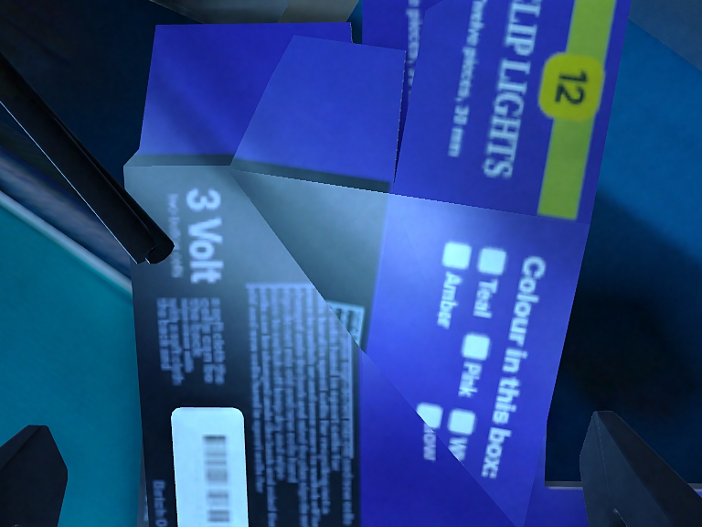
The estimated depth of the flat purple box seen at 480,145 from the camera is 12 cm.
